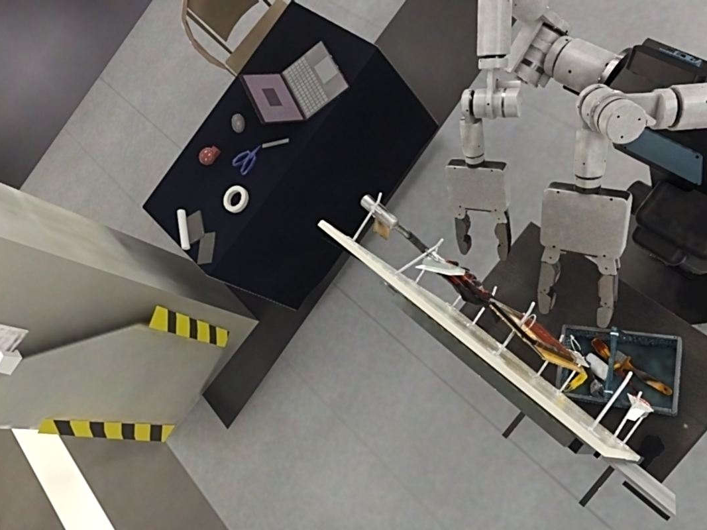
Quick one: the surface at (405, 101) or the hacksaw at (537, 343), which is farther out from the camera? The surface at (405, 101).
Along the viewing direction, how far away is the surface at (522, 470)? 267 cm.
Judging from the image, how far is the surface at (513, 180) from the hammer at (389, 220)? 204 cm.
